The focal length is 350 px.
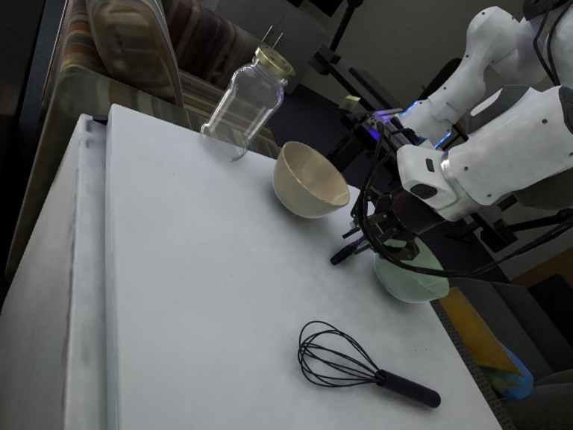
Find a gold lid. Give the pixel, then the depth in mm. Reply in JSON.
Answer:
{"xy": [282, 69], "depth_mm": 490}

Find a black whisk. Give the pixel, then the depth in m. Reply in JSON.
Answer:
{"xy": [423, 391], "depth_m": 0.475}

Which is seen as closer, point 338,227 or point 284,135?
point 338,227

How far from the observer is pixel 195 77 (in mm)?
1263

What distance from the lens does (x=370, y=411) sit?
42.9 cm

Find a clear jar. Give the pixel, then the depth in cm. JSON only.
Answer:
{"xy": [265, 97], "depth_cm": 50.4}

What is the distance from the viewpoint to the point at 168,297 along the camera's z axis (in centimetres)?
36.1

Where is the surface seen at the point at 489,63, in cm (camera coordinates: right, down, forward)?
(56.4, -42.3, 96.1)

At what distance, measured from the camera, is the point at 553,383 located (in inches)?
45.76

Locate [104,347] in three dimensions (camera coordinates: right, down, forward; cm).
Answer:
(-17.2, 12.5, 32.5)

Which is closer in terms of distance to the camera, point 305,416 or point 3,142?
point 305,416

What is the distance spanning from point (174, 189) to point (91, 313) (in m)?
0.188

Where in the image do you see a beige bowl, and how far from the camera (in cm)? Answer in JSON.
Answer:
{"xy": [298, 175], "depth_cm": 66.7}

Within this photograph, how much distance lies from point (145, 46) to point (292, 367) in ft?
1.901

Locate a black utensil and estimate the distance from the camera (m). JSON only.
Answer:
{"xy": [354, 246], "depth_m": 0.633}

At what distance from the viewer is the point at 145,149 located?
0.482 m

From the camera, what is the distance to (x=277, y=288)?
468 mm

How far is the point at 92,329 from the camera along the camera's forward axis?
0.329 m

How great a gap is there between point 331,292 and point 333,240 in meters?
0.126

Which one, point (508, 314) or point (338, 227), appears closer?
point (338, 227)

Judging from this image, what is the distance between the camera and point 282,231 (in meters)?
0.557

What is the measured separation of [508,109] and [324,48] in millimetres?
1118
